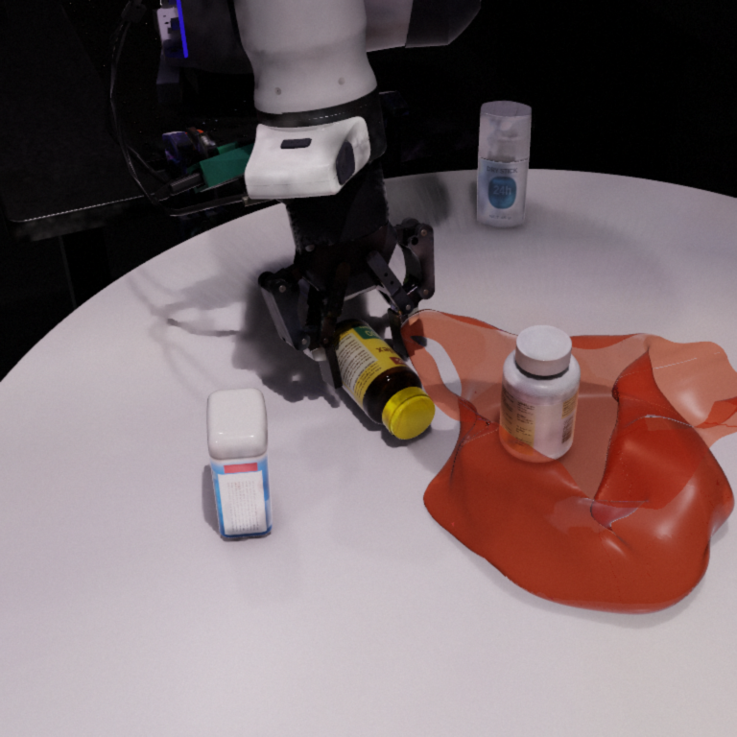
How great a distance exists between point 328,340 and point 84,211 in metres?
0.409

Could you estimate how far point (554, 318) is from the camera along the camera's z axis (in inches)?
38.64

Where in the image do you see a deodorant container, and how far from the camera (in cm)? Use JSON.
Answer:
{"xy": [495, 184], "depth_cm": 105.3}

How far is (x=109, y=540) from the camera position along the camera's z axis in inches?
31.96

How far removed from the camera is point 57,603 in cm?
77.2

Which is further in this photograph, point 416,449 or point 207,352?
point 207,352

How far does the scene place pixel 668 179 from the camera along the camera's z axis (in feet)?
6.652

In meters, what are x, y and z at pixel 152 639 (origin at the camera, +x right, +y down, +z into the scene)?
(-0.142, 0.178, 0.747)

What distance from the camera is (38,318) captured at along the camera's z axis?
2.712 m

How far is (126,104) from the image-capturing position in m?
1.295

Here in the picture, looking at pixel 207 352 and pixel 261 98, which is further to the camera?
pixel 207 352

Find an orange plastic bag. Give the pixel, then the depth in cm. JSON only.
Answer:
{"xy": [645, 529], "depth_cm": 74.5}

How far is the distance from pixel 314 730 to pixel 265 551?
0.146 metres

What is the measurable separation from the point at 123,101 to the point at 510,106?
49.6cm

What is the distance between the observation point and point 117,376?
0.945 meters

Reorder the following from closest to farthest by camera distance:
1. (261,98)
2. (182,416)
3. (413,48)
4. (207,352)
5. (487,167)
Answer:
(261,98), (182,416), (207,352), (487,167), (413,48)

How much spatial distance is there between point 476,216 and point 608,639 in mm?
492

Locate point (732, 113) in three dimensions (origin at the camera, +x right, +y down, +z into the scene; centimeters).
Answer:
(61.8, -43.3, 192.9)

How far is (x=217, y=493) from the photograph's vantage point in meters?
0.776
